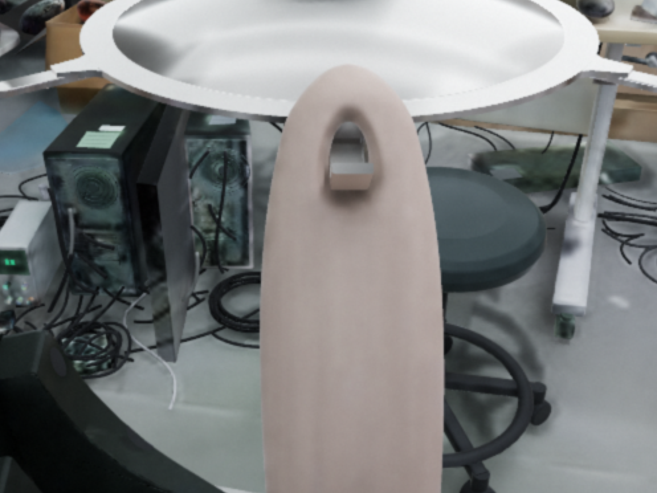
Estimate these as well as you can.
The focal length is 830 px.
* **depth at the steel utensil stand located at (182,27) (feet):** 0.4
* **the beige ladle located at (351,341) camera depth (feet):** 0.3
* **Distance (the steel utensil stand located at (182,27), the black stool located at (481,216)) (feet):** 3.7
* **shallower of the black stool located at (481,216) and the spot at (584,445):** black stool located at (481,216)
